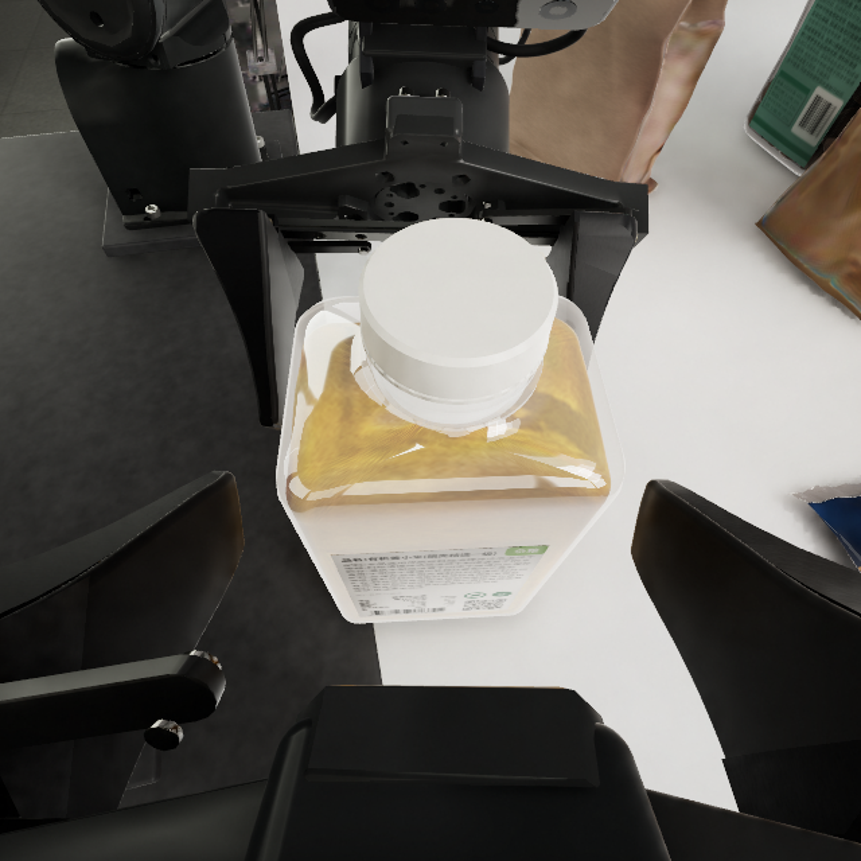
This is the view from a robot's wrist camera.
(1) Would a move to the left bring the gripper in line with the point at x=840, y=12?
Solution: No
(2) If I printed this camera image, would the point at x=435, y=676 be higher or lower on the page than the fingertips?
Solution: Lower
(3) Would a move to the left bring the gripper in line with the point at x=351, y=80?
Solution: Yes
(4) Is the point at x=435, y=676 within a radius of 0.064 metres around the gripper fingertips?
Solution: No
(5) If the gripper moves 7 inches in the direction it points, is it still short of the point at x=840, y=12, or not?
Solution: Yes
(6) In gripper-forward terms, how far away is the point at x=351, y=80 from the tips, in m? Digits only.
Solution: 0.092
